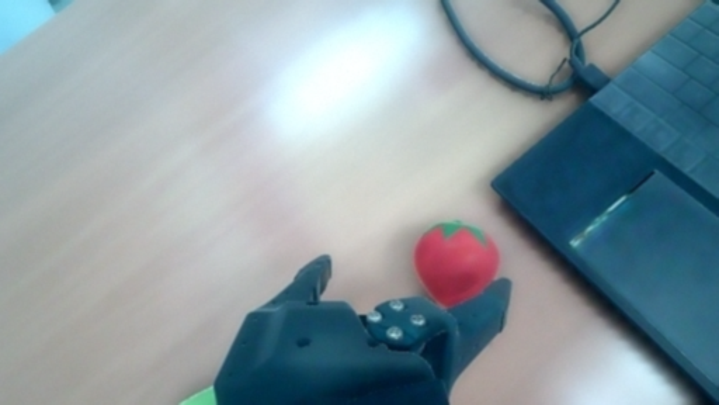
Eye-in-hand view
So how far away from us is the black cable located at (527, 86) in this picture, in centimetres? 26.2 cm
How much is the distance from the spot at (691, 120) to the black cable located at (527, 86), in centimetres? 10.4 cm
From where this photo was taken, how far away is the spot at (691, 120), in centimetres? 22.4 cm
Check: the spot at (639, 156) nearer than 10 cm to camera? nope
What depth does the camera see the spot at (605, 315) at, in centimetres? 21.7 cm
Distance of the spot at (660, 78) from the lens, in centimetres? 23.5 cm
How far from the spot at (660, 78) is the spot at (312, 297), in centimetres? 27.7 cm
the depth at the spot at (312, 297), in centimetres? 15.4 cm
